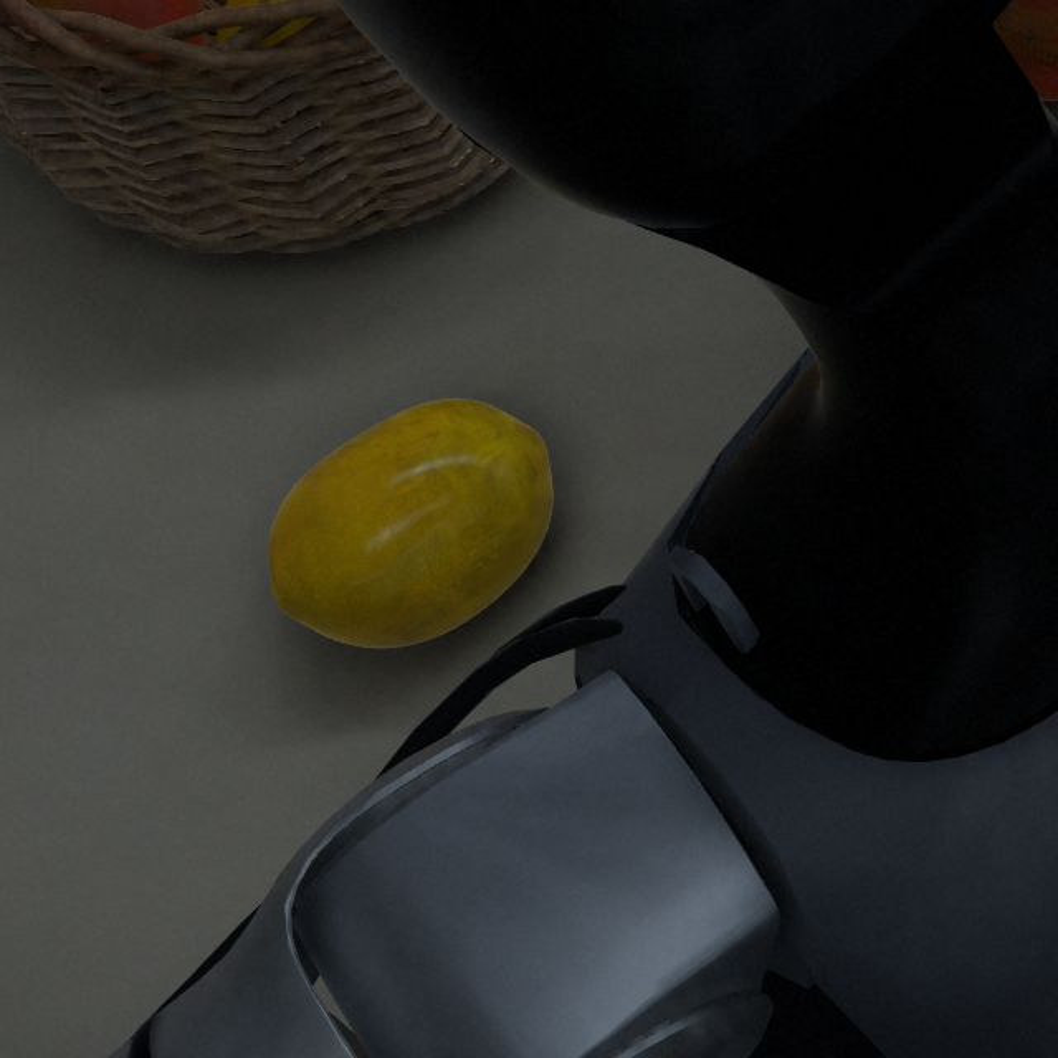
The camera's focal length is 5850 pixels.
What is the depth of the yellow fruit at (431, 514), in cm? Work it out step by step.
True size ≈ 7.6 cm
Edges: (284, 612), (543, 440)
Size in pixels = √((543 - 284)² + (612 - 440)²) = 311 px
Distance from the camera = focal length · true size / size in pixels = 5850 · 7.6 / 311 = 143.0 cm
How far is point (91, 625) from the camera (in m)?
1.492
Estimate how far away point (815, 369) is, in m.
1.092
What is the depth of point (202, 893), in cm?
144.6
